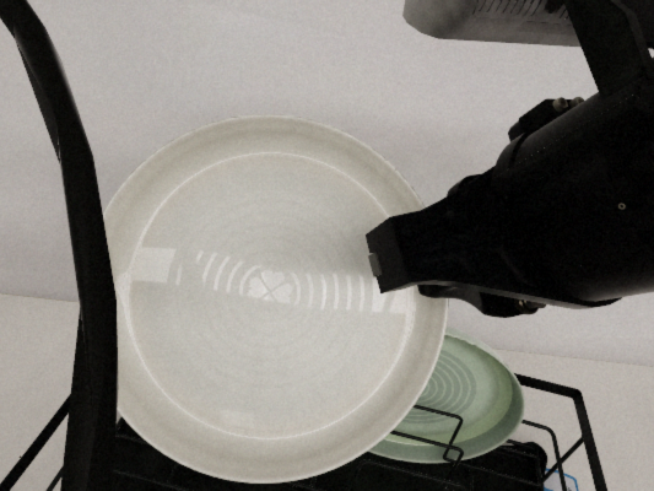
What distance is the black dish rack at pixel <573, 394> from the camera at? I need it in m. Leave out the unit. 0.393
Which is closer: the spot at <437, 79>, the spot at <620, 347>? spot at <437, 79>
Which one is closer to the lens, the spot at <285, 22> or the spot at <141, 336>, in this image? spot at <141, 336>
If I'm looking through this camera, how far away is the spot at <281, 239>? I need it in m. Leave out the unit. 0.243
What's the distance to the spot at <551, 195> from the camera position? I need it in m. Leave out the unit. 0.128
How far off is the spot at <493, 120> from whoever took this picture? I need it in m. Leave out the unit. 0.388
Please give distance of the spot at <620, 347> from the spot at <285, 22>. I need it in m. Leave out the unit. 0.562
